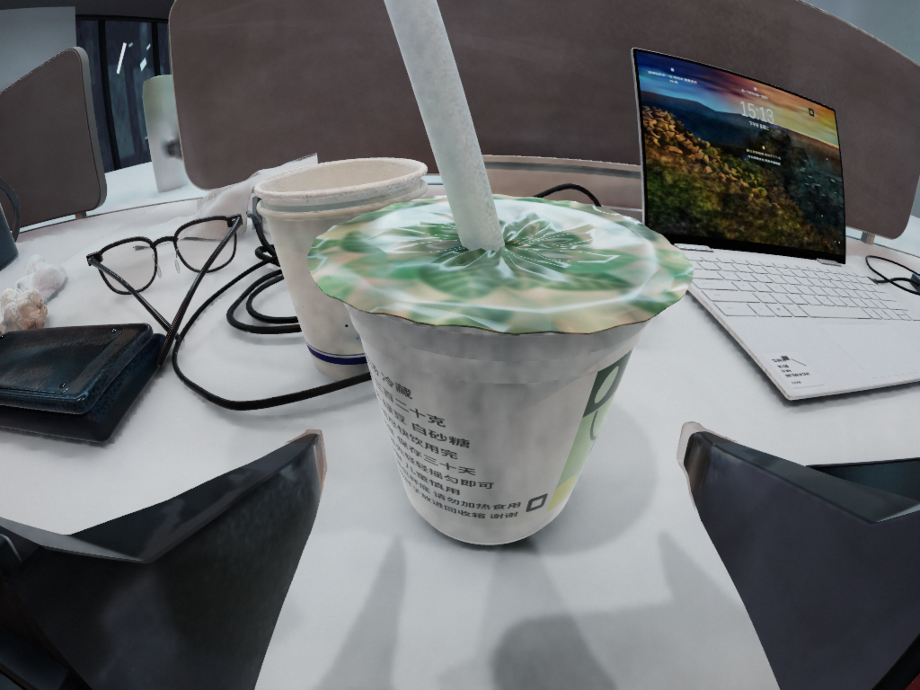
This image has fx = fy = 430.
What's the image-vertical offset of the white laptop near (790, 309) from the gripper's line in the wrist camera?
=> Up 0.3 cm.
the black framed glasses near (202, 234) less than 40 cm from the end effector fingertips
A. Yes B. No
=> A
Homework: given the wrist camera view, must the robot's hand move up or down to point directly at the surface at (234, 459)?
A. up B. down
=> B
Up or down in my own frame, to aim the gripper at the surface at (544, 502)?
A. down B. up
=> A
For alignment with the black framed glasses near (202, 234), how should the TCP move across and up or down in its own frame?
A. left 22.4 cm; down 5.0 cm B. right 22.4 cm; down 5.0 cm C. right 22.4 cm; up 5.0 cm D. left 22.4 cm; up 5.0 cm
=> D
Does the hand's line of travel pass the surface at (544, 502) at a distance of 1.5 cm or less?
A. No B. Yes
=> A
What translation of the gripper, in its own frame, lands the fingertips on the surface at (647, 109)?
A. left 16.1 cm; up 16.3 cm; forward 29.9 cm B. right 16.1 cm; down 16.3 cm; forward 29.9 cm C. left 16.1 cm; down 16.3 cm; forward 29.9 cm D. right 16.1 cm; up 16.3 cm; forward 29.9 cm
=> D
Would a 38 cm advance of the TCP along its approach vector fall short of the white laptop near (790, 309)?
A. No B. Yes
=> A
